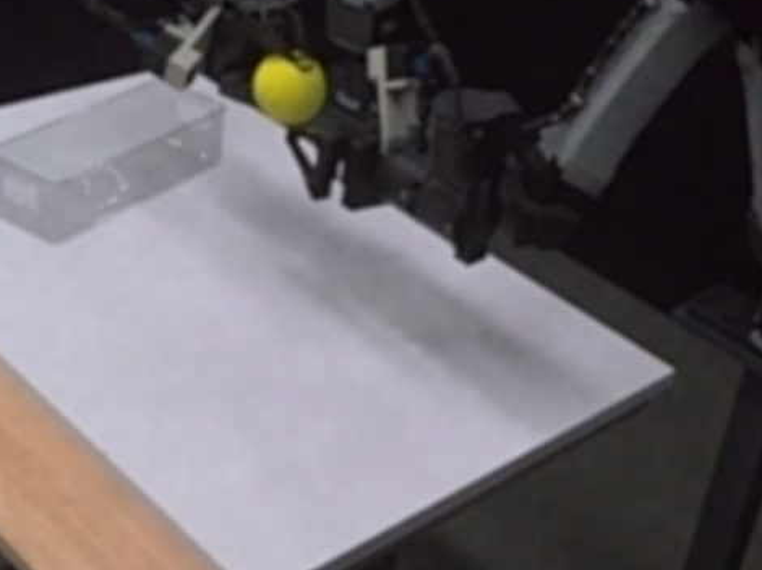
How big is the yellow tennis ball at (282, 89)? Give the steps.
Actual span ≈ 6.5 cm
Edge pixels: (254, 85), (324, 97)
Span in pixels = √((324 − 254)² + (97 − 85)²) = 71 px
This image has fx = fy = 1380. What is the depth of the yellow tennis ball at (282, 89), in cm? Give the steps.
Distance = focal length × actual span / span in pixels = 1380 × 6.5 / 71 = 126.3 cm
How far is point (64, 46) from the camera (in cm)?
281.2
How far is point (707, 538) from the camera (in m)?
1.477
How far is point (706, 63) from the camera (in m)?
2.417
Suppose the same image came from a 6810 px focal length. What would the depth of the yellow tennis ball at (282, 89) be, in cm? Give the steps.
Distance = focal length × actual span / span in pixels = 6810 × 6.5 / 71 = 623.5 cm
